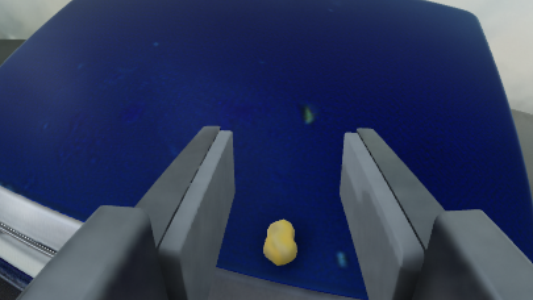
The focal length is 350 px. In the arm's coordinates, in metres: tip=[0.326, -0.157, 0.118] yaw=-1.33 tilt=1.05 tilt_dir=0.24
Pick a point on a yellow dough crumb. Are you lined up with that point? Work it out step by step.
Yellow dough crumb: pixel (275, 242)
Going straight down, the gripper lands at: (285, 222)
Offset right in the image ≈ -0.003 m
Offset up in the image ≈ -0.009 m
Image right, in the arm's axes = (cos(yaw), sin(yaw)) = (cos(-1.33), sin(-1.33)) = (0.238, -0.971)
Image up, in the arm's axes = (-sin(yaw), cos(yaw)) = (0.971, 0.238)
Move = offset right · image right + offset up · image up = -0.003 · (0.238, -0.971) + (-0.009) · (0.971, 0.238) = (-0.009, 0.001) m
New position = tip + move = (0.326, -0.157) + (-0.009, 0.001) = (0.317, -0.156) m
Distance to move = √((-0.009)² + 0.001²) = 0.009 m
Lined up (within 0.02 m)? 0.009 < 0.02, so yes
